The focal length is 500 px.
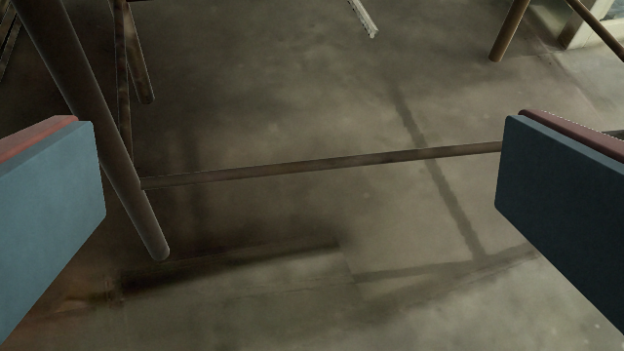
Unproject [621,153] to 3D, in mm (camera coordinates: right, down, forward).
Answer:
(43, -3, 69)

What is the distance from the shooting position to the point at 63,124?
8.7 cm

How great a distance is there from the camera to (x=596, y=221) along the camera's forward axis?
0.224 feet

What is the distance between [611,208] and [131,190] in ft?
1.700

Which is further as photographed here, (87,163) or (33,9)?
(33,9)

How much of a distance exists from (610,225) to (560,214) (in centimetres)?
1.2

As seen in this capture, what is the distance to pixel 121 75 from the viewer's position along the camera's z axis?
639mm

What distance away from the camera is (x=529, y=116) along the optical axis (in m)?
0.093

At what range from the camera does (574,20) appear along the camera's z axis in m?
1.037

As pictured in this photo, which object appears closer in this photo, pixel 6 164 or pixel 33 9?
pixel 6 164

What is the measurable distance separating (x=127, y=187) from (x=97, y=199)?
453 mm

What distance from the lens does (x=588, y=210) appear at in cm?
7.0

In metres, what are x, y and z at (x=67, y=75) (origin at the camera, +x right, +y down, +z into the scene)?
(-0.176, -0.072, 0.357)

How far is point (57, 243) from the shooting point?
77mm

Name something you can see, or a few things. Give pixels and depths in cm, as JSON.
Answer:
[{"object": "long brown bars", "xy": [17, 26], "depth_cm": 99.2}, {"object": "thin pale rod", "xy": [363, 19], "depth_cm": 20.9}]

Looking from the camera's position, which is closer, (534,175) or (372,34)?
(534,175)

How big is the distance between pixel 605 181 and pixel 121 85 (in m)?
0.639

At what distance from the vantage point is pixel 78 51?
350 mm
